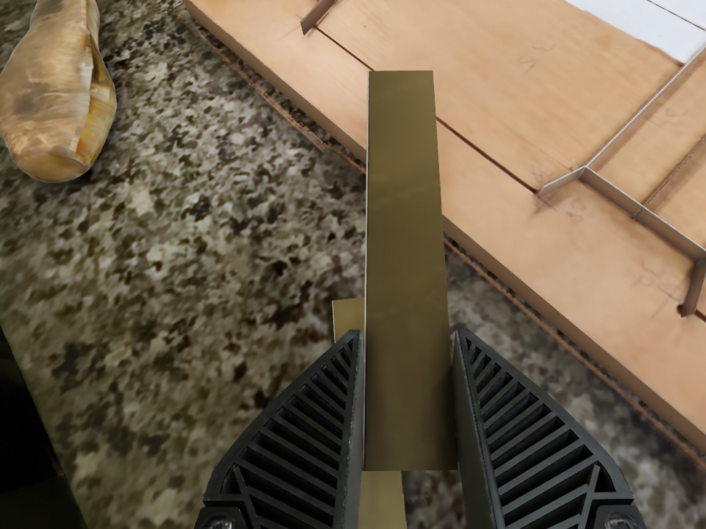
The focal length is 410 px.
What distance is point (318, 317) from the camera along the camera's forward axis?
0.198 m

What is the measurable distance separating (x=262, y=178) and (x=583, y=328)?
177 mm

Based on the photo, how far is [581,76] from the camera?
0.710 feet

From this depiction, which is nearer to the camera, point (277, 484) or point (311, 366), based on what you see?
point (277, 484)

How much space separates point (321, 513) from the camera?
0.233 feet

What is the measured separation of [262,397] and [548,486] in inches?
5.53

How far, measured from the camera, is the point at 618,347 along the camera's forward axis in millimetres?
161

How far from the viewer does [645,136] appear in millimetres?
198

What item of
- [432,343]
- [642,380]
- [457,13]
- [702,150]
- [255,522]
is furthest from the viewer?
[457,13]

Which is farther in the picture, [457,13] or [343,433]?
[457,13]

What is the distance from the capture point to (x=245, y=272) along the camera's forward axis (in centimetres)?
21.2

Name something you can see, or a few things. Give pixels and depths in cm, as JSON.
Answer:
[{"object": "olive brown strip", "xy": [407, 292], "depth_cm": 11.8}, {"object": "brown lumpy block", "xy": [49, 103], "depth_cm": 22.7}]

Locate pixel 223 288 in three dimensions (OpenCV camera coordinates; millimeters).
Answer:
(-63, 12, 210)

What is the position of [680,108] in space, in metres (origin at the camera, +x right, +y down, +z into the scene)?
(0.172, -0.082, 0.202)

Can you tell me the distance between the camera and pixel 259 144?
24.2cm

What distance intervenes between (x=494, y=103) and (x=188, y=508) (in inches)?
9.36

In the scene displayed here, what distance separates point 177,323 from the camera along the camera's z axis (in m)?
0.206

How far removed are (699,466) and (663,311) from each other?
2.50 inches
